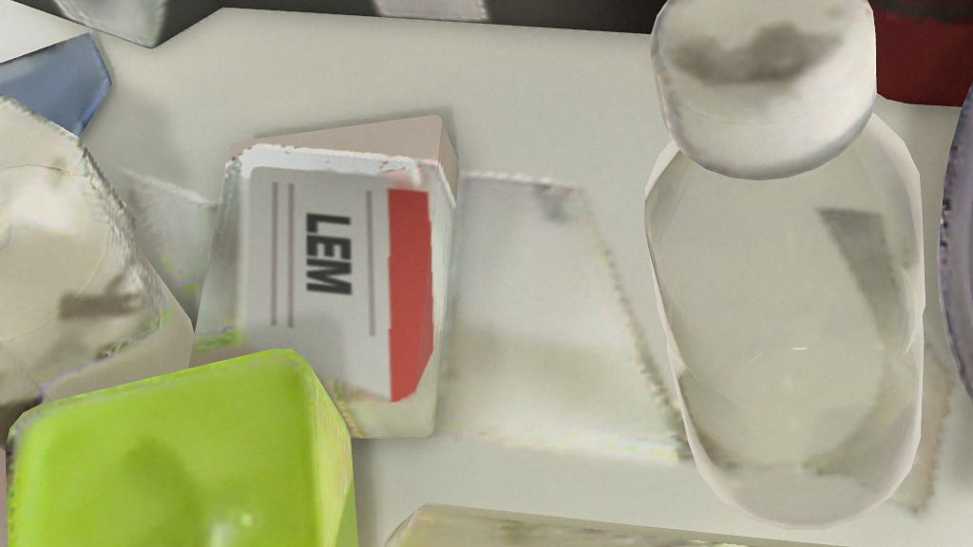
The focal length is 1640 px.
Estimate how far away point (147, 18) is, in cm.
40.1
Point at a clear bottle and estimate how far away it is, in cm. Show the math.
Pixel: (806, 406)
Edge pixels: (667, 346), (923, 311)
Size in pixels = √((923 − 667)² + (346 − 311)²) = 258 px
Real size ≈ 4.1 cm
Distance from the camera = focal length × real size / size in pixels = 1640 × 4.1 / 258 = 26.1 cm
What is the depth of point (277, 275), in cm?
34.3
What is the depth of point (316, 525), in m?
0.281
